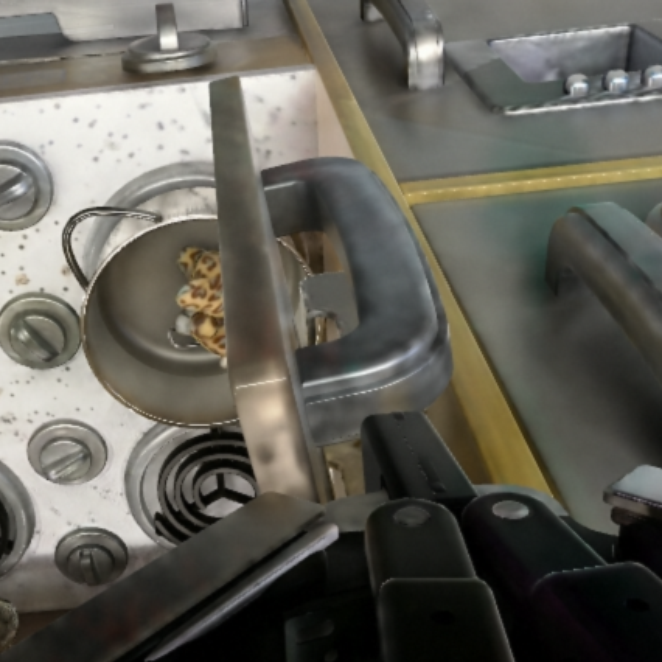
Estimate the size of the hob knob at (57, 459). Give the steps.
Physical span ~ 3.5 cm
Endpoints: (38, 459), (91, 459)
Span in the image = 91 - 38 = 53 px
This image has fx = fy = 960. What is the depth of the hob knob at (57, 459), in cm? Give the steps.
Depth = focal length * physical span / span in the image = 960 * 3.5 / 53 = 63.4 cm
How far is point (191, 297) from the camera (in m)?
0.51
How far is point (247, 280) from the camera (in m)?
0.17
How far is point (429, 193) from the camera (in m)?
0.36
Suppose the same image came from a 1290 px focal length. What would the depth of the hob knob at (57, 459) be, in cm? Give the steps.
Depth = focal length * physical span / span in the image = 1290 * 3.5 / 53 = 85.2 cm
